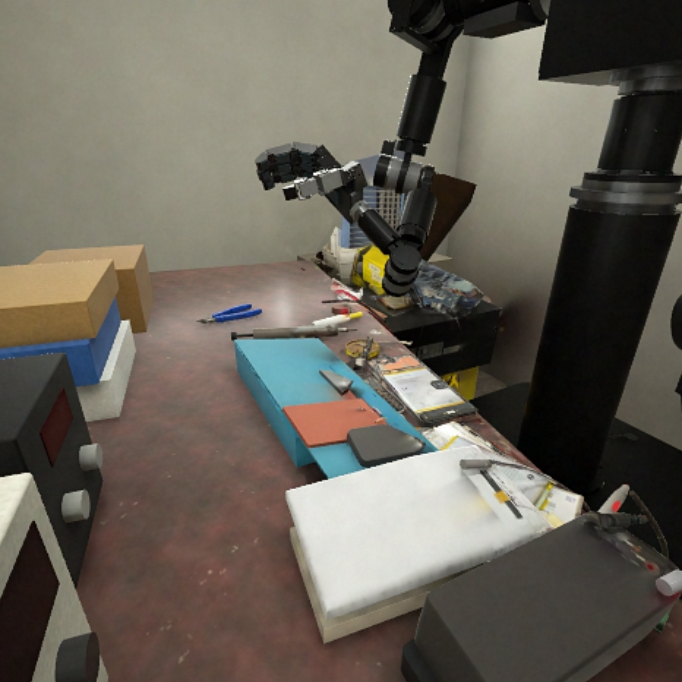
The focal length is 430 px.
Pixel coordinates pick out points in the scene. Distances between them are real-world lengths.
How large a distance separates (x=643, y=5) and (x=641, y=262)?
34.1cm

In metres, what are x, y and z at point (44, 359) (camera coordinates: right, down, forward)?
(-0.229, 0.014, 0.329)

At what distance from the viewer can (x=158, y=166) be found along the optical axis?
146.6 centimetres

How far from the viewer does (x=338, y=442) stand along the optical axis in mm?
397

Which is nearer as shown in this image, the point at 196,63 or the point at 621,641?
the point at 621,641

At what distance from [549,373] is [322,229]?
126.0 centimetres

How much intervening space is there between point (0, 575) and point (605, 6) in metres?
0.87

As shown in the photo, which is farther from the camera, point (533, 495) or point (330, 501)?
point (533, 495)

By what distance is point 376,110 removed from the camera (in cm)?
178.6

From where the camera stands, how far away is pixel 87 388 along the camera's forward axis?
1.539 feet

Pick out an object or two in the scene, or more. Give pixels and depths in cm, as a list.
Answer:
- light blue slab (280, 369): 51.8 cm
- opened phone (414, 385): 55.0 cm
- dark grey slab (378, 442): 39.4 cm
- tan box (82, 286): 48.5 cm
- dark grey box (587, 609): 23.1 cm
- white rectangular package (365, 539): 28.9 cm

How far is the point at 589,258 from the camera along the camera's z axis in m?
0.71

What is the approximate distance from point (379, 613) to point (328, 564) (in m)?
0.05

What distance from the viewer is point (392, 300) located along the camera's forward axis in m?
1.24

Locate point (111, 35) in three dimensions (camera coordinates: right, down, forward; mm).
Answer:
(-682, -907, 1286)

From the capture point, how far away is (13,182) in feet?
4.23

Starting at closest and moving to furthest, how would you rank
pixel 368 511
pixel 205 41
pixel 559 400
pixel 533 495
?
pixel 368 511, pixel 533 495, pixel 559 400, pixel 205 41

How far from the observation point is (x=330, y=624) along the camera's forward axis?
0.876 ft
